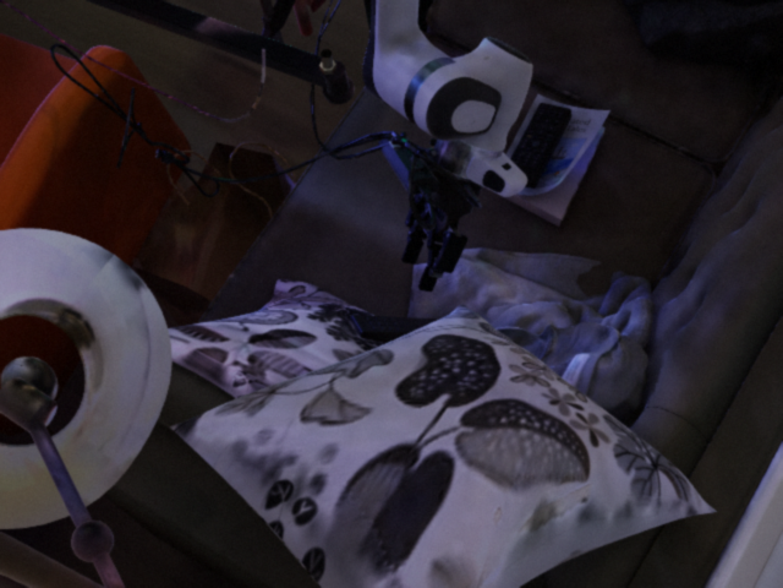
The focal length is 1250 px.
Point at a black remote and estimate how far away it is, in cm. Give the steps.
Pixel: (546, 116)
Opposite edges: (522, 134), (554, 151)
Size in the image = √((554 − 522)² + (151 − 134)²) = 36 px
Actual size ≈ 5.9 cm
Distance = focal length × actual size / size in the image = 1250 × 5.9 / 36 = 204.9 cm
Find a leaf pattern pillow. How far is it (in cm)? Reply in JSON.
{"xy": [427, 414], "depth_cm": 138.6}
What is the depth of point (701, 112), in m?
2.025
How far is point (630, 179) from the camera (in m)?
1.983
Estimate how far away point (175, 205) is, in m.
2.159
